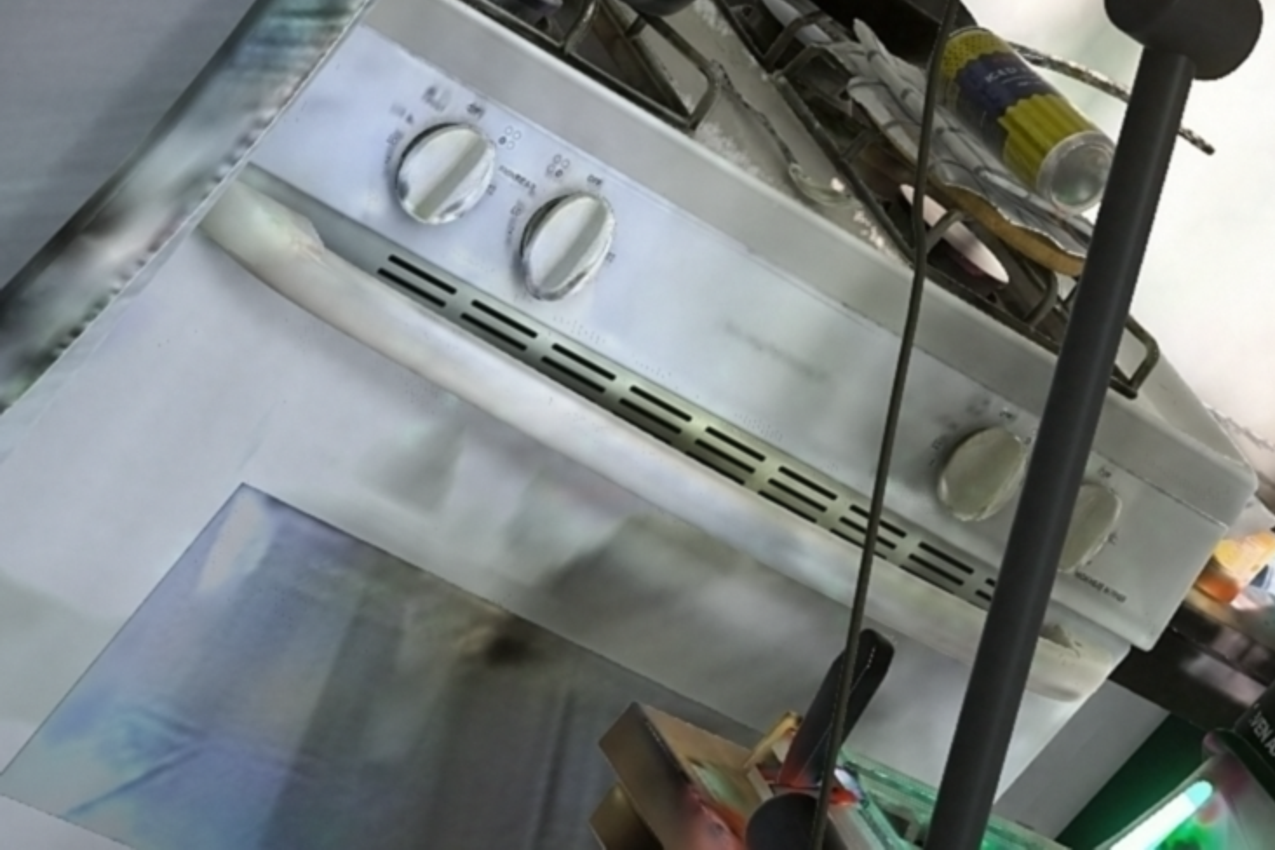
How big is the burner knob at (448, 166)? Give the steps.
Actual size ~ 5.6 cm
Edge pixels: (406, 209), (482, 133)
Size in pixels = sqrt((482 - 406)**2 + (209 - 133)**2) = 107 px
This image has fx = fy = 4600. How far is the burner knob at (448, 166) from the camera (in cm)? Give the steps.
Depth = focal length * actual size / size in pixels = 4600 * 5.6 / 107 = 240.7 cm
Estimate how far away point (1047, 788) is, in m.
4.08
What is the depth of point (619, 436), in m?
2.47
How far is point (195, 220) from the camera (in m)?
2.26
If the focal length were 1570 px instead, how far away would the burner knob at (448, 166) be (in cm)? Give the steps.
Depth = focal length * actual size / size in pixels = 1570 * 5.6 / 107 = 82.2 cm
